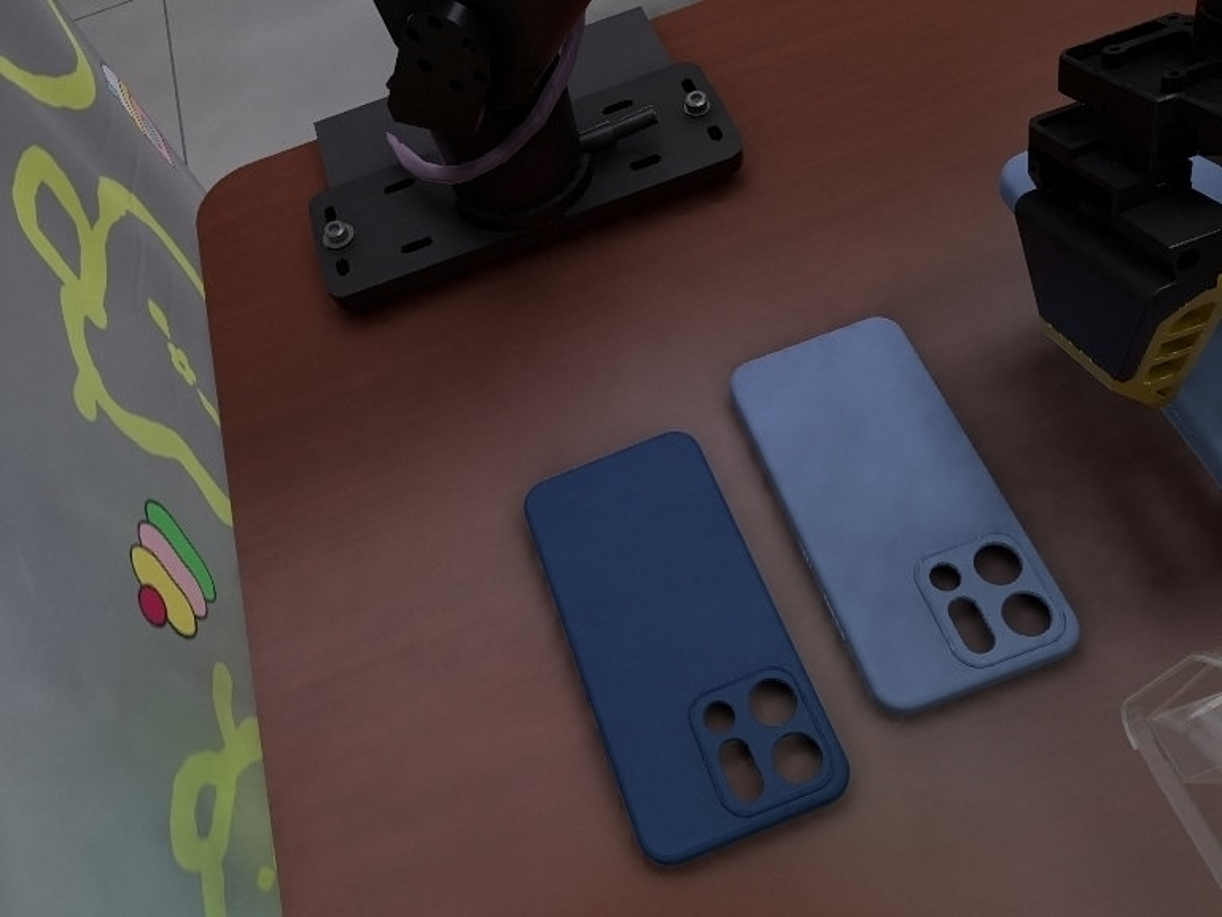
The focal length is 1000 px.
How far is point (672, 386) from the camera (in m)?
0.415
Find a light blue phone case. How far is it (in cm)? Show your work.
Pixel: (872, 457)
Opposite edges: (817, 336), (987, 686)
Apparent span = sqrt((987 - 817)^2 + (686 - 336)^2) = 389 px
Physical span ≈ 14.8 cm
Depth = focal length * physical span / apparent span = 1000 * 14.8 / 389 = 38.0 cm
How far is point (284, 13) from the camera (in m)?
1.825
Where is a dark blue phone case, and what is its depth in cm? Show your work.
Pixel: (677, 620)
Opposite edges: (604, 456), (755, 833)
Apparent span = sqrt((755 - 604)^2 + (833 - 456)^2) = 406 px
Physical span ≈ 14.8 cm
Depth = focal length * physical span / apparent span = 1000 * 14.8 / 406 = 36.5 cm
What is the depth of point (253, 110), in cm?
170.5
